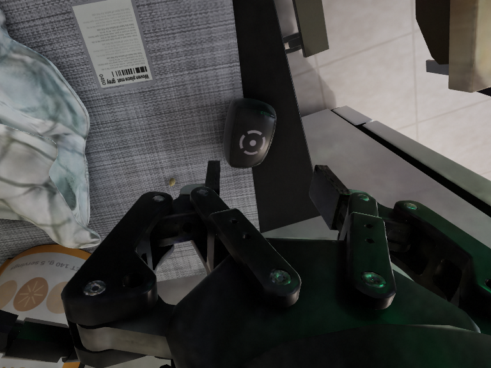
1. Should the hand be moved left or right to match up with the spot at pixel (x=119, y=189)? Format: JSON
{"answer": "left"}
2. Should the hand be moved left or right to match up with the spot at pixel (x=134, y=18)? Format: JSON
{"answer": "left"}
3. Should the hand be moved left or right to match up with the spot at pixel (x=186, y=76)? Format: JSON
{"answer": "left"}
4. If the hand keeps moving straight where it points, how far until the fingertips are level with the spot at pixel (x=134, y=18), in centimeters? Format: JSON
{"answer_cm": 10.1}
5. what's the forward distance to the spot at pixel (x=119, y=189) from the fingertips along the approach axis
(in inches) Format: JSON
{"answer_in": 4.1}
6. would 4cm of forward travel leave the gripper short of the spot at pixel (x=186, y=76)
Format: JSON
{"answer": true}
